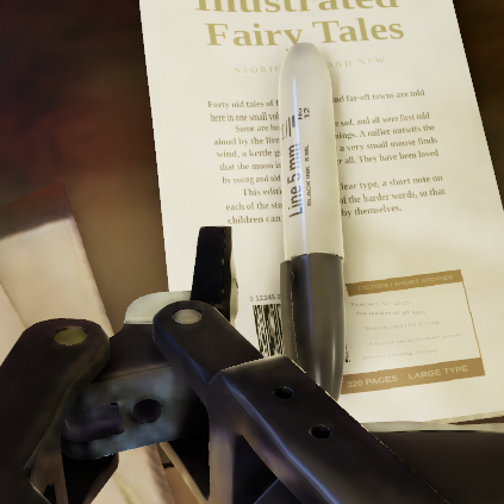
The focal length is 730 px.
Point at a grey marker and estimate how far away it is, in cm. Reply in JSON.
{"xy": [305, 106], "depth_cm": 25.6}
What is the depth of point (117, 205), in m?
0.290
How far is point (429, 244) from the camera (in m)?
0.265
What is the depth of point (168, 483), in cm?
26.2
